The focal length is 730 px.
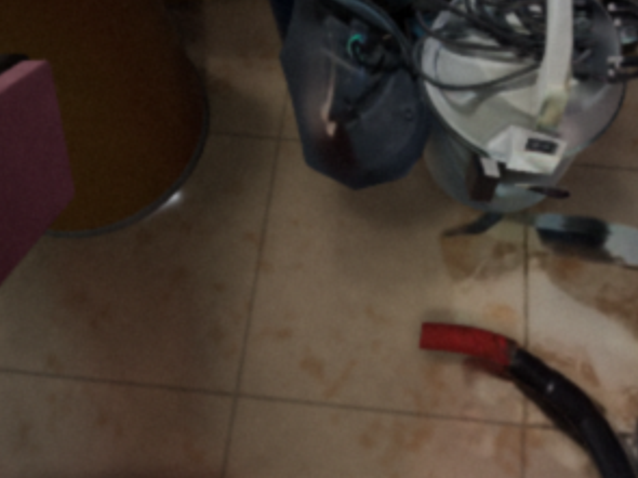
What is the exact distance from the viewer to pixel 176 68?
102.0 cm

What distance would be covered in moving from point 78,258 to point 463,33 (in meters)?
0.68

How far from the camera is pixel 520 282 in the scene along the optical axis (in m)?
1.09

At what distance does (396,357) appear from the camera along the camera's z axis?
3.526 ft

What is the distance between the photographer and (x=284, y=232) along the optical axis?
45.05 inches

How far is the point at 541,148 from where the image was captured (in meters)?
0.81

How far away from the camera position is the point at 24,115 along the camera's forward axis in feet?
0.28

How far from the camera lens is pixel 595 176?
1134 mm

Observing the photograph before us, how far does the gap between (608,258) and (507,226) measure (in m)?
0.16

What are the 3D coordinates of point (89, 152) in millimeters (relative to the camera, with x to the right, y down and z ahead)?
(-291, -113, 940)

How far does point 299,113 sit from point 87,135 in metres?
0.28

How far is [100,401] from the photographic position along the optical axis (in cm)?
108.9

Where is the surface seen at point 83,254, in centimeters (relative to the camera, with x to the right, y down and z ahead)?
(-36.1, 1.9, 115.8)

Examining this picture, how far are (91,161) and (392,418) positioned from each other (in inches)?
21.20
